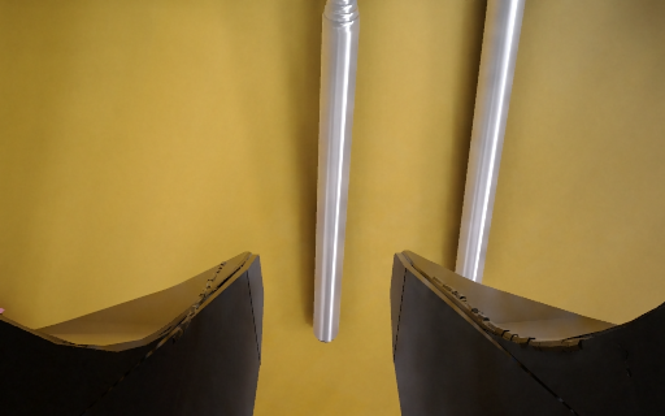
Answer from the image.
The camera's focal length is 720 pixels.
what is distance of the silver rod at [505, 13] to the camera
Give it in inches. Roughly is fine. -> 7
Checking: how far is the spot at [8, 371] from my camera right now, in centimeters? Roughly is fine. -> 3
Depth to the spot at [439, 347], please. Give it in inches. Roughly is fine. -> 3
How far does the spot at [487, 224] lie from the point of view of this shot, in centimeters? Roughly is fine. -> 23
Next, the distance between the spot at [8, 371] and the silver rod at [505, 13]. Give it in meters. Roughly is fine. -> 0.17
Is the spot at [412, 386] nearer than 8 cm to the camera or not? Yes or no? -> no
